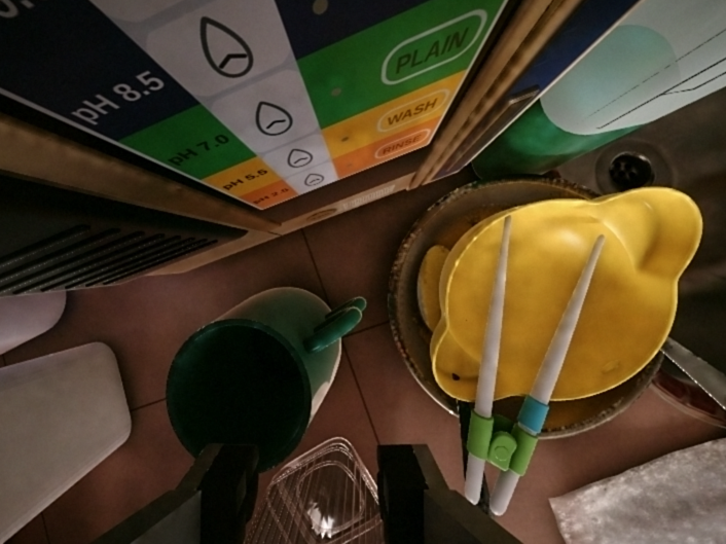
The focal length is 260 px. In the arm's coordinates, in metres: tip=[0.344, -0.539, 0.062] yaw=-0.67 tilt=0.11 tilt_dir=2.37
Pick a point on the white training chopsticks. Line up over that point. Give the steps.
White training chopsticks: pixel (493, 436)
Going straight down, the gripper lands at: (345, 339)
Offset right in the image ~ 0.082 m
Offset up in the image ~ -0.031 m
Image right, in the arm's axes = (cos(yaw), sin(yaw)) = (cos(-0.67), sin(-0.67)) = (0.784, -0.621)
Image up, in the arm's axes = (-sin(yaw), cos(yaw)) = (0.621, 0.784)
Move = offset right * image right + offset up * image up = 0.082 * (0.784, -0.621) + (-0.031) * (0.621, 0.784) = (0.045, -0.075) m
New position = tip + move = (0.344, -0.539) + (0.045, -0.075) = (0.389, -0.614) m
Length of the move = sqrt(0.045**2 + (-0.075)**2) = 0.087 m
Lined up to begin with (within 0.02 m)? 0.087 >= 0.02, so no
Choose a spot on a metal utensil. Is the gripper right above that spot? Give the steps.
Metal utensil: pixel (679, 353)
Going straight down, the gripper lands at: (345, 339)
Offset right in the image ~ 0.189 m
Offset up in the image ~ 0.012 m (measured parallel to the ground, though from here the point appears below the landing spot)
Image right, in the arm's axes = (cos(yaw), sin(yaw)) = (cos(-0.67), sin(-0.67)) = (0.784, -0.621)
Image up, in the arm's axes = (-sin(yaw), cos(yaw)) = (0.621, 0.784)
Move = offset right * image right + offset up * image up = 0.189 * (0.784, -0.621) + 0.012 * (0.621, 0.784) = (0.156, -0.108) m
New position = tip + move = (0.344, -0.539) + (0.156, -0.108) = (0.500, -0.647) m
Length of the move = sqrt(0.156**2 + (-0.108)**2) = 0.190 m
Lined up (within 0.02 m)? 0.190 >= 0.02, so no
